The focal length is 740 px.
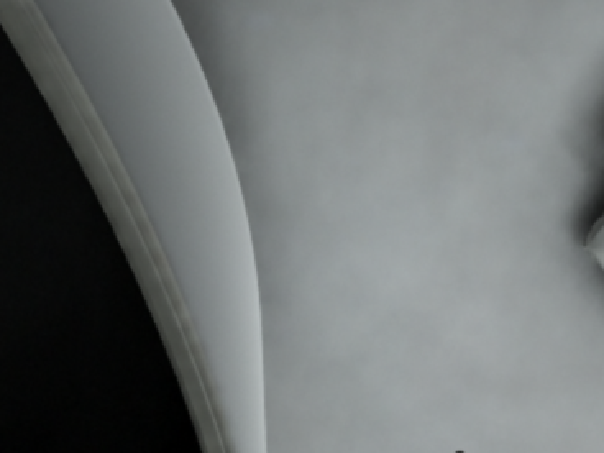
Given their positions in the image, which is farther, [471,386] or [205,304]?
[471,386]

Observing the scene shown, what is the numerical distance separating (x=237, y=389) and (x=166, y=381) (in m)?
0.102

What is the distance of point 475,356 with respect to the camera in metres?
0.169

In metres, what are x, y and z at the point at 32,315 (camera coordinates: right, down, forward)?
(-0.058, 0.019, 0.154)

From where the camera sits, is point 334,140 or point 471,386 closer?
point 334,140

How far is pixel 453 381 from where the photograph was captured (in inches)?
6.70

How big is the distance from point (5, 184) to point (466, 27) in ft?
0.313

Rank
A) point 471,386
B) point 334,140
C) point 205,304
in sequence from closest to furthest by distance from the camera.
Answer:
point 205,304, point 334,140, point 471,386

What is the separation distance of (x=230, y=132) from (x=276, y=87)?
0.013 m

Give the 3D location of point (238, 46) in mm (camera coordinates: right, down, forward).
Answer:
(-12, -34, 143)

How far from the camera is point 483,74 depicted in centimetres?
14.9

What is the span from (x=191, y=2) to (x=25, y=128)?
1.59 inches

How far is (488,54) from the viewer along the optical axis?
14.8 centimetres

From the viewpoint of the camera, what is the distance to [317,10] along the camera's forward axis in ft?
0.467

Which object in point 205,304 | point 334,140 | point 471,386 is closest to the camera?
point 205,304

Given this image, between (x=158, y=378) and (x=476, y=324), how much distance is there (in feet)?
0.234

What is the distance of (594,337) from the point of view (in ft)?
0.556

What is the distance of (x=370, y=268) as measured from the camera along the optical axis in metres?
0.160

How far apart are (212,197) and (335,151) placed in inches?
3.22

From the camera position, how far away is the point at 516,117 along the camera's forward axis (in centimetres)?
15.2

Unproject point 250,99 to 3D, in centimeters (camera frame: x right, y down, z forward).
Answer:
(-1.0, -2.5, 14.6)

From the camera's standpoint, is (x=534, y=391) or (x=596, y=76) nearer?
(x=596, y=76)

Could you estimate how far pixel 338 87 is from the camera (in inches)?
5.80
